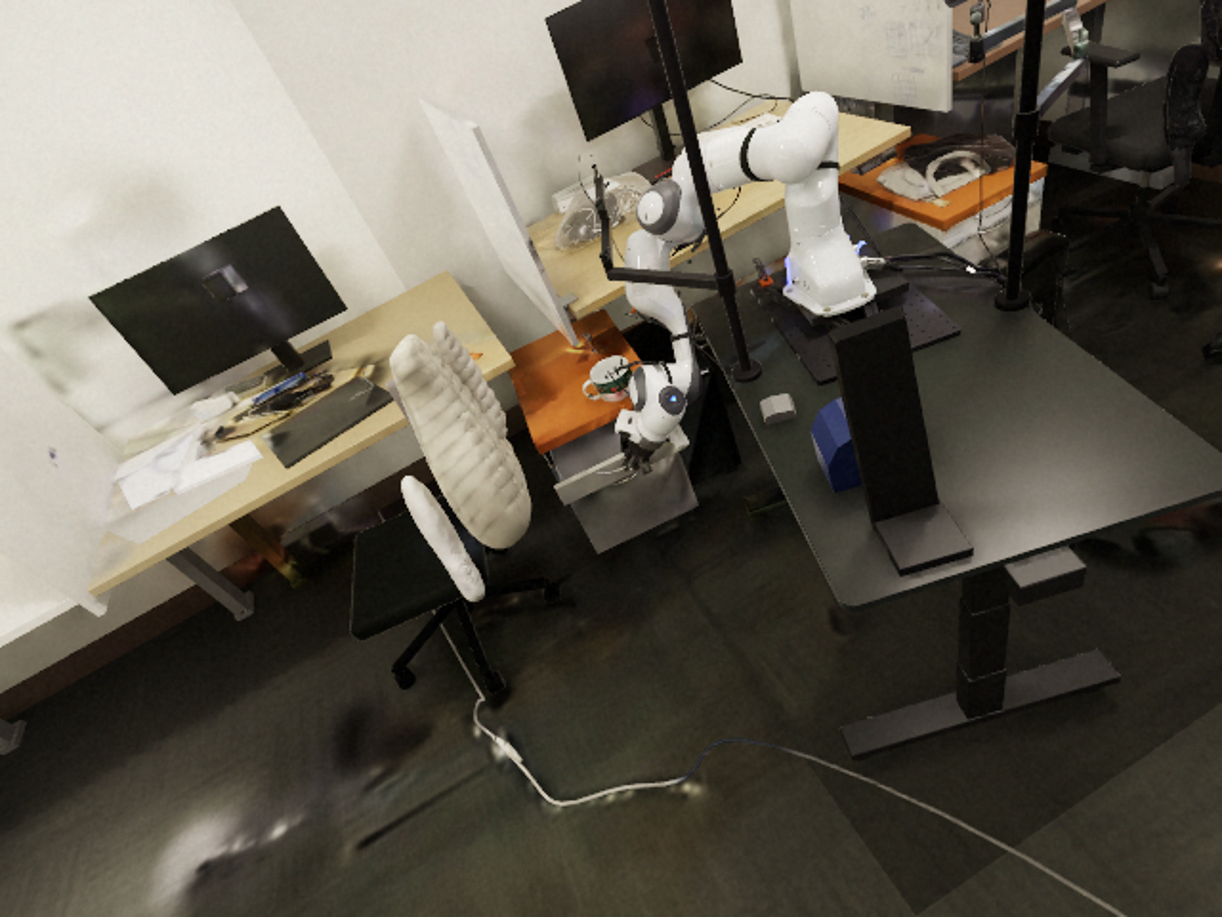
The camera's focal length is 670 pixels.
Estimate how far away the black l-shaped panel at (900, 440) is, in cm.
93.6
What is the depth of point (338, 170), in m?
2.201
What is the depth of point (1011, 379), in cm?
123.5
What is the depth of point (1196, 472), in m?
0.988
